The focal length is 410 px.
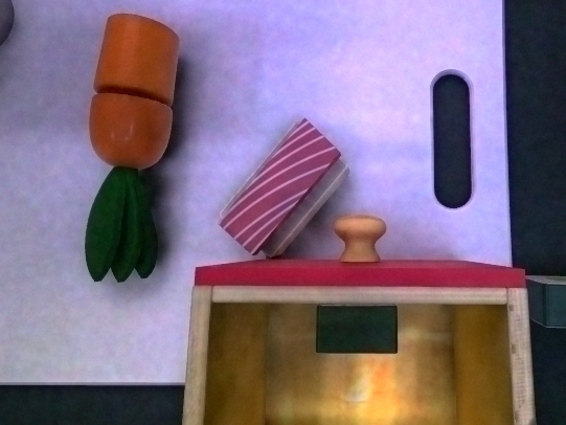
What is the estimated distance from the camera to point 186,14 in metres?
0.258

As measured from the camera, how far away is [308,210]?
0.214 meters

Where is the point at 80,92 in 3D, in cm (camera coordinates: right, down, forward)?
(-11.6, -7.3, 26.9)

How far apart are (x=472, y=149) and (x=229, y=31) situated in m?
0.162

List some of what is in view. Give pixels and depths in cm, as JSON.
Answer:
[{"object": "dark green block", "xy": [551, 295], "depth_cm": 17.5}, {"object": "toy salmon sushi", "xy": [308, 156], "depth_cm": 20.4}, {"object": "orange toy carrot", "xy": [115, 241], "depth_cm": 22.9}]

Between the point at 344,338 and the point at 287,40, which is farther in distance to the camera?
the point at 287,40

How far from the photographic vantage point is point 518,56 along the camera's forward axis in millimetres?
217

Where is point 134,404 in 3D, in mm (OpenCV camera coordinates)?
(-78, 106, 257)

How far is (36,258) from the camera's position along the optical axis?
26.8 cm

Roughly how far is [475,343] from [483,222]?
7.5 cm

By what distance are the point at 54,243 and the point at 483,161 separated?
25.1cm

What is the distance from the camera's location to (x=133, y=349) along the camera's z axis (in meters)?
0.253

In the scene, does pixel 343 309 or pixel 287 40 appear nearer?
pixel 343 309

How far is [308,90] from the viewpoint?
0.239 metres

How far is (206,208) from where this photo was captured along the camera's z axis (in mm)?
248

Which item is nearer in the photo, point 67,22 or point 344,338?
point 344,338

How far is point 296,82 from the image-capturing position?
9.48 inches

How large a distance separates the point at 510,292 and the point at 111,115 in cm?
19.9
